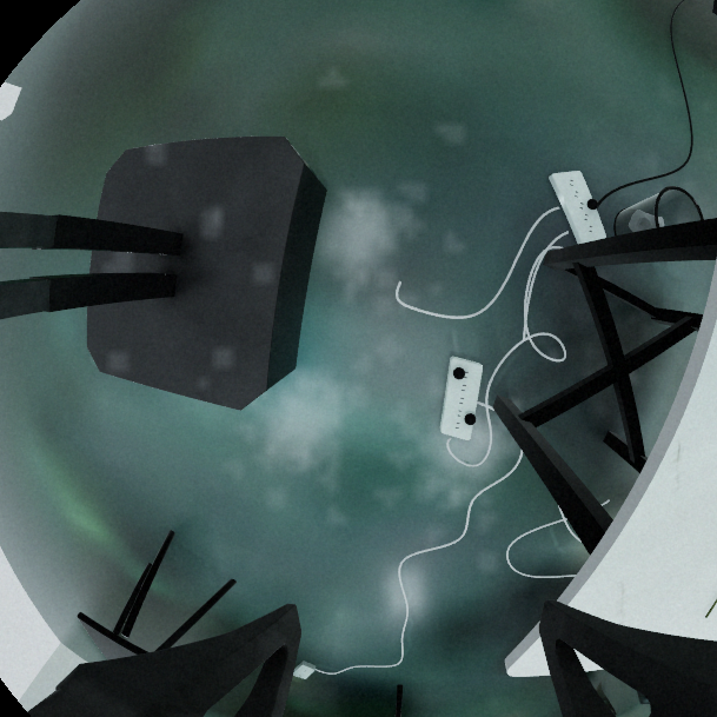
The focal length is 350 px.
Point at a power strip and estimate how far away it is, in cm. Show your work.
Position in the image: (453, 418)
Edge pixels: (454, 436), (467, 360)
Apparent size = √((467 − 454)² + (436 − 360)²) = 77 px
Physical size ≈ 22.0 cm
Distance from the camera = focal length × physical size ÷ apparent size = 350 × 22.0 ÷ 77 = 100.0 cm
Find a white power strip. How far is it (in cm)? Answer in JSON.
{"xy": [575, 204], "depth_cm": 79.3}
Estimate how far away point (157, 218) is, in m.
0.595
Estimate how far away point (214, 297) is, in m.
0.648
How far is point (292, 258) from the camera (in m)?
0.681
